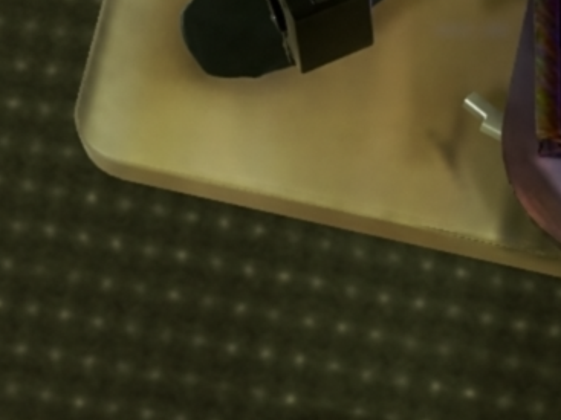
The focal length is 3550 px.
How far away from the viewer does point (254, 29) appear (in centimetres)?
128.0

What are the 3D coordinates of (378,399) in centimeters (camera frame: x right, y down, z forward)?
(5.7, 11.1, 208.3)

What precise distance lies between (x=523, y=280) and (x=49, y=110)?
304 millimetres

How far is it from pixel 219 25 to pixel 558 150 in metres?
0.131

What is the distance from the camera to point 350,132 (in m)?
1.311

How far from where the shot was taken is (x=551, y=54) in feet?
4.210

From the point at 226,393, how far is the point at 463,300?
0.152 m

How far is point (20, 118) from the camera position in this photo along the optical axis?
2.146 metres

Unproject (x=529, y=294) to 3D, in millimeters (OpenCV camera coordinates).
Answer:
(148, 50, 2108)

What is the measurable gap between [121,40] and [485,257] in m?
0.158

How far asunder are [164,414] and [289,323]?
93 millimetres

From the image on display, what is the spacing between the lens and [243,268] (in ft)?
6.929

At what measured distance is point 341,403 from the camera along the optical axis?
2.081 metres

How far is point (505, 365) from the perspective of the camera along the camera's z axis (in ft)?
6.861

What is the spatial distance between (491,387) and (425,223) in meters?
0.797

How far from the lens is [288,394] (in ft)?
6.834

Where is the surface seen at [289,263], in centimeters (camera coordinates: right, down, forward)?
(0.5, 3.2, 211.3)

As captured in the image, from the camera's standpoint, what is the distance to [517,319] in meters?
2.102
